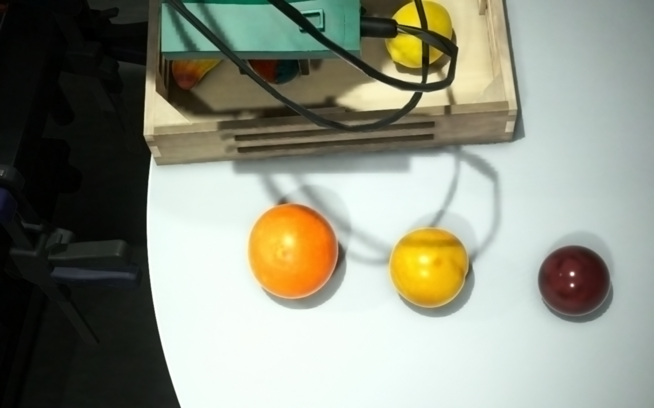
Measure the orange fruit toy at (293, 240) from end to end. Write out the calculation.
True span ≈ 7.2 cm
Edges: (293, 203), (293, 298)
Span in the image = 298 - 203 = 95 px
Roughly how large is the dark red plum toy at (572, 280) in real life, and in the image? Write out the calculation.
True span ≈ 5.4 cm
Edges: (537, 280), (610, 280)
Span in the image = 610 - 537 = 73 px
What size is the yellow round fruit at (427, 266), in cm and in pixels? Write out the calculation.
True span ≈ 6.0 cm
Edges: (415, 304), (440, 229)
Span in the image = sqrt((440 - 415)^2 + (304 - 229)^2) = 79 px
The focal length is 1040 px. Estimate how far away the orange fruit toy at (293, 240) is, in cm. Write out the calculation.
Distance = focal length * true span / span in the image = 1040 * 7.2 / 95 = 78.8 cm
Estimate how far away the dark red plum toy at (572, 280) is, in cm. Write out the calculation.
Distance = focal length * true span / span in the image = 1040 * 5.4 / 73 = 76.9 cm
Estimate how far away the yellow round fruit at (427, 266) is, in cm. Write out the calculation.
Distance = focal length * true span / span in the image = 1040 * 6.0 / 79 = 79.0 cm
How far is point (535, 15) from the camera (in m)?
0.929
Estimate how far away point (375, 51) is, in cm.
91.6
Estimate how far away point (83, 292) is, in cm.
164.8
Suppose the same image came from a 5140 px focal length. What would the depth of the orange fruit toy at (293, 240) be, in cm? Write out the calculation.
Distance = focal length * true span / span in the image = 5140 * 7.2 / 95 = 389.6 cm
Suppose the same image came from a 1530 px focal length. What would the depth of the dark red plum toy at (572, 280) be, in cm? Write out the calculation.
Distance = focal length * true span / span in the image = 1530 * 5.4 / 73 = 113.2 cm
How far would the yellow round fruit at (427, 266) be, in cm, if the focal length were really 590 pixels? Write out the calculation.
Distance = focal length * true span / span in the image = 590 * 6.0 / 79 = 44.8 cm
